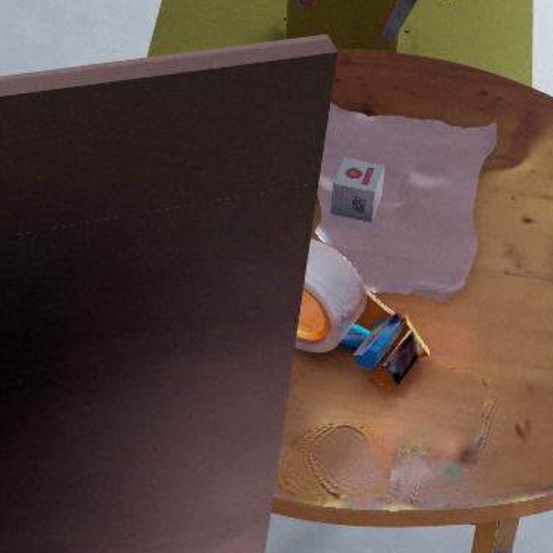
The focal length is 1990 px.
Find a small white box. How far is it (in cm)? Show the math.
Position in the image: (366, 185)
Endpoints: (351, 218), (363, 162)
Apparent span = sqrt((363 - 351)**2 + (218 - 162)**2) = 57 px
Real span ~ 5.6 cm
Depth = focal length * real span / apparent span = 1990 * 5.6 / 57 = 195.5 cm
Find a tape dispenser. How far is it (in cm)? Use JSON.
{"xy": [378, 327], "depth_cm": 175.8}
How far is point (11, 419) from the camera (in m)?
0.845
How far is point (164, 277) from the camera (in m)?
0.807
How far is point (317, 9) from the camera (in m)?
2.444
